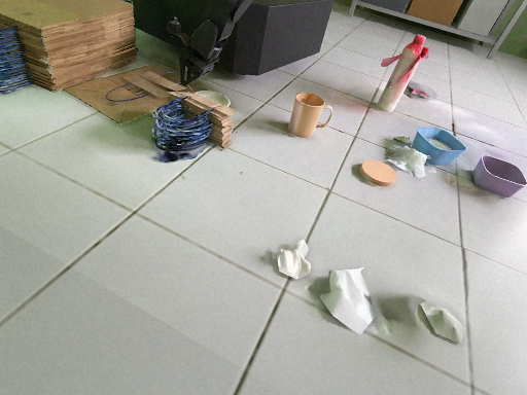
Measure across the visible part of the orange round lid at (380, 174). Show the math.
Physical size: about 9.0 cm
Edge pixels: (362, 165), (395, 181)
Apparent size = sqrt((395 - 362)^2 + (181 - 165)^2) = 37 px
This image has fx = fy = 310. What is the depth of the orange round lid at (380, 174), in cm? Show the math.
Distance from the camera = focal length * physical size / apparent size = 310 * 9.0 / 37 = 75.4 cm
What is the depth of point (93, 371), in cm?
37.9
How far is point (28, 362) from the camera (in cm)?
37.4
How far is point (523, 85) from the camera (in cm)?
175.2
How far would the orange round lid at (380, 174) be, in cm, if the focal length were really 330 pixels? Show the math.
Distance from the camera = focal length * physical size / apparent size = 330 * 9.0 / 37 = 80.3 cm
